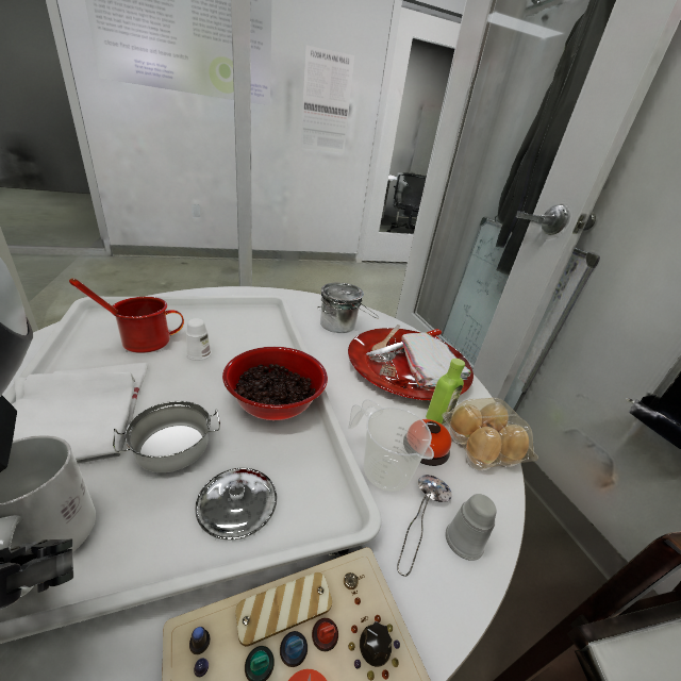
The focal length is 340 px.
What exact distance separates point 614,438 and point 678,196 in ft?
2.37

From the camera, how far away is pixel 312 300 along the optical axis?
3.119 feet

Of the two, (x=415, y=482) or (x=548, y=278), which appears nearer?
(x=415, y=482)

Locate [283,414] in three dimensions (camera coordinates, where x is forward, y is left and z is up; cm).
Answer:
(50.1, 8.4, -10.9)

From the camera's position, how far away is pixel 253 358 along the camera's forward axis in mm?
589

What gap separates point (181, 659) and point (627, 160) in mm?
1469

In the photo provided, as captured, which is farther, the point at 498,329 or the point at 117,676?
the point at 498,329

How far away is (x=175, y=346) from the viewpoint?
66.5 centimetres

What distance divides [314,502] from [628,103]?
48.39 inches

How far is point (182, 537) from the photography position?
36.3 cm

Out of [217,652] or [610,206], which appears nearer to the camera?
[217,652]

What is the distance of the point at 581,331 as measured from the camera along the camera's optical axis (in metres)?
1.17

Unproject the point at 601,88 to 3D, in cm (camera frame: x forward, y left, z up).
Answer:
(94.9, -72.9, 70.3)

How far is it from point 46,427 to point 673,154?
1489mm

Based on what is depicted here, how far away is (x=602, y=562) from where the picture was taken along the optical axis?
1135 millimetres

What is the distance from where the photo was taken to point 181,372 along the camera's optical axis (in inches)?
23.55

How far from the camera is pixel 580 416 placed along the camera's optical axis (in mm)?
1191
